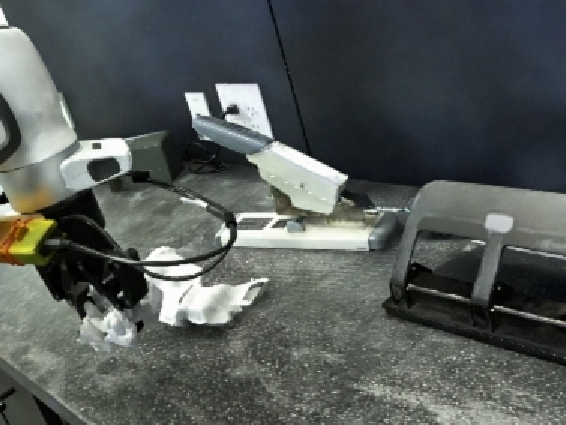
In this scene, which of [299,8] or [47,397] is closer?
[47,397]

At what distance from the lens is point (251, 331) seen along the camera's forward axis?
2.821 ft

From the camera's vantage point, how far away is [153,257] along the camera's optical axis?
3.057 ft

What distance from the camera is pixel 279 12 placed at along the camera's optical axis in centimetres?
114.1

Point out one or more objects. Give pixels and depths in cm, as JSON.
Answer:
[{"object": "black hole punch", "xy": [506, 320], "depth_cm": 69.8}, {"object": "heavy duty stapler", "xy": [298, 224], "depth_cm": 101.6}]

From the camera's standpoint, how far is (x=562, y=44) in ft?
2.694

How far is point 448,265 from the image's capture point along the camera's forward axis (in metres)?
0.874

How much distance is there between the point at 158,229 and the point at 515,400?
774mm

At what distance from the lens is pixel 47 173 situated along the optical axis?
2.105 ft

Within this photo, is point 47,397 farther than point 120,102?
No

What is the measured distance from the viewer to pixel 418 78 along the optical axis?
1.003 metres

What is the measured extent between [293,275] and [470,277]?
252mm

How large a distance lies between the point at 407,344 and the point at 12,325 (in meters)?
0.639

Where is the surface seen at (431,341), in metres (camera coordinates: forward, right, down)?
(0.745, 0.165, 0.143)

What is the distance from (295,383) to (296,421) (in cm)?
5.8

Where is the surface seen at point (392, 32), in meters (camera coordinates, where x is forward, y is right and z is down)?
(0.994, 0.167, -0.275)

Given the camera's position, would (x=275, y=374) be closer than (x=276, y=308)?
Yes

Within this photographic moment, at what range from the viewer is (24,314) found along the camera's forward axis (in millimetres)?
1075
